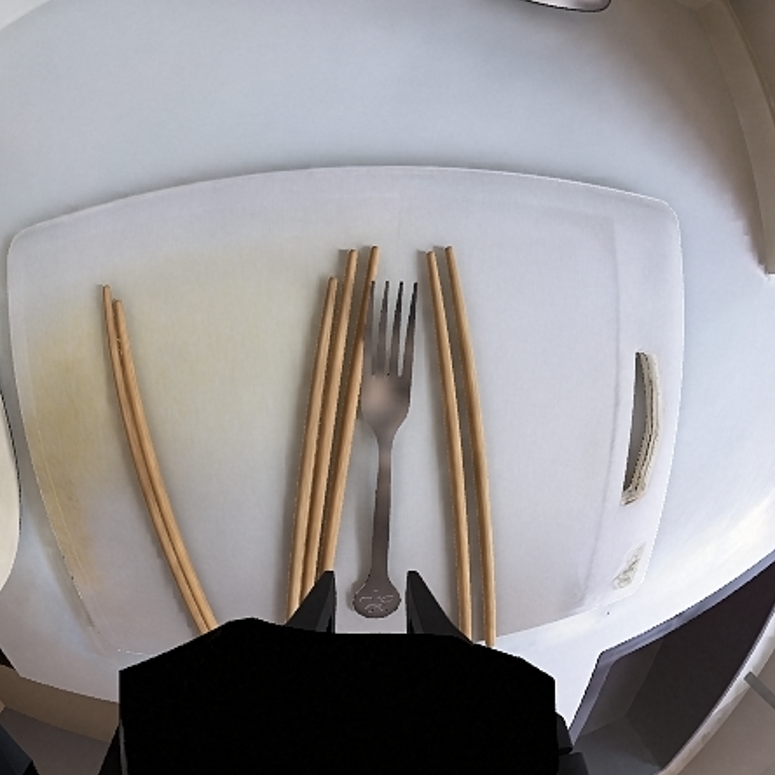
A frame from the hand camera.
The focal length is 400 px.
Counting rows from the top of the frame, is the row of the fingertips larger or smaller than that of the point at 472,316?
Larger
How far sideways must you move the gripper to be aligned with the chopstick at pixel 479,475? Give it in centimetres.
Right by 5.2 centimetres
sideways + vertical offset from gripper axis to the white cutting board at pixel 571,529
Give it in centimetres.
Right by 11.9 centimetres, down by 5.0 centimetres
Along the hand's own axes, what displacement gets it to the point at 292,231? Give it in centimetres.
Left by 3.5 centimetres, up by 11.0 centimetres, forward by 8.6 centimetres
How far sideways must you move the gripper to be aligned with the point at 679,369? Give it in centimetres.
Right by 19.2 centimetres
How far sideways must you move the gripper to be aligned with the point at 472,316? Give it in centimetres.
Right by 4.6 centimetres
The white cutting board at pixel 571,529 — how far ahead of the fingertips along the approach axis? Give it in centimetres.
7.6 centimetres
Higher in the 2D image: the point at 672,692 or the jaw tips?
The jaw tips
